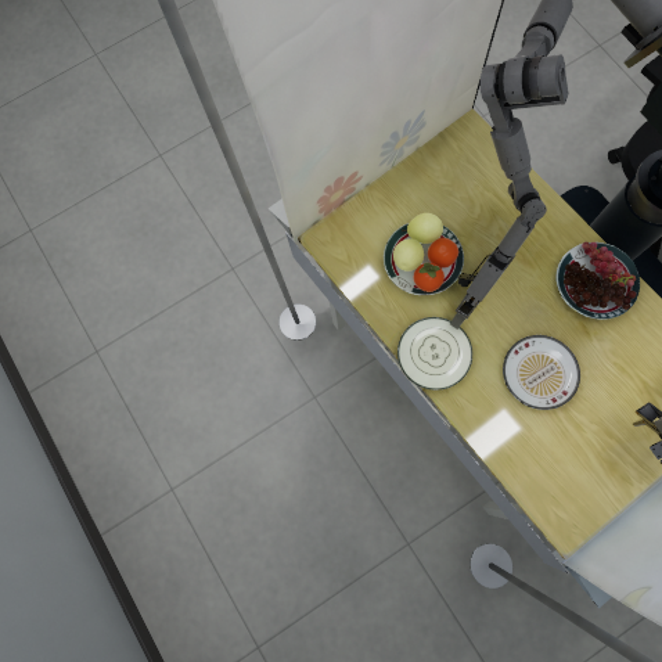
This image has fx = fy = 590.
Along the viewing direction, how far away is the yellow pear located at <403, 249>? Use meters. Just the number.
1.41
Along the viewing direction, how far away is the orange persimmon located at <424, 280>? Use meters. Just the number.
1.40
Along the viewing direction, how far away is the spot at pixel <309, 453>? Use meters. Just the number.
2.10
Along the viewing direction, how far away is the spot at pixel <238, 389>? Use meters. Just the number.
2.18
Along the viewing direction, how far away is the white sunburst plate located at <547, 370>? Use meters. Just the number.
1.39
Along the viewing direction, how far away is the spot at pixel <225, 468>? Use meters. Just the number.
2.10
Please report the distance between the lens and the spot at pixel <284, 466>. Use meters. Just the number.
2.10
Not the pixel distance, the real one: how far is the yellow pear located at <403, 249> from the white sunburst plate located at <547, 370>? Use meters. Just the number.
0.45
